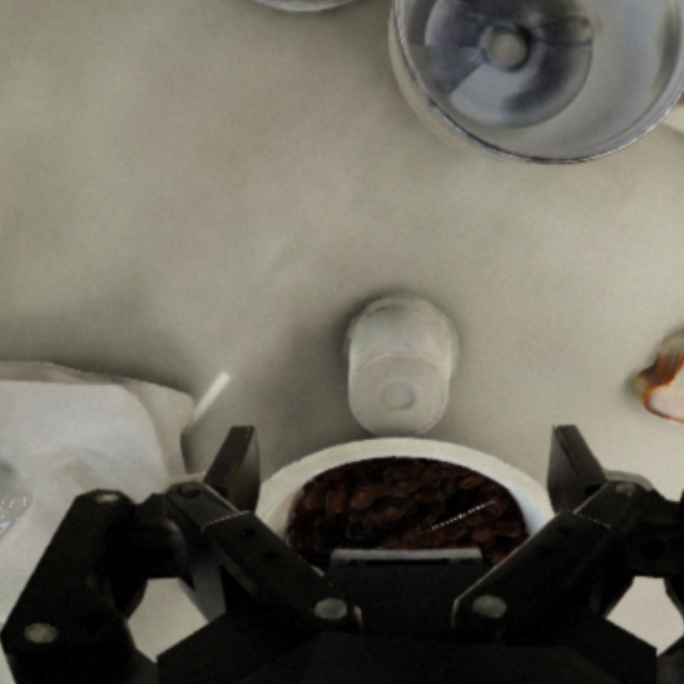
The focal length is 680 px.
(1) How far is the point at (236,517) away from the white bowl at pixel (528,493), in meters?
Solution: It's about 0.152 m.
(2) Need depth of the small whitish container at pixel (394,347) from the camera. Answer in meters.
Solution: Around 0.250 m.
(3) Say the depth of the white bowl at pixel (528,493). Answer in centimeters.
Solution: Close to 25.2 cm.
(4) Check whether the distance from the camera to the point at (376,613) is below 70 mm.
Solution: no
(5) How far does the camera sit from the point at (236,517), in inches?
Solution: 5.2 in, roughly.
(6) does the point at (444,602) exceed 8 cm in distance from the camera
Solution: yes
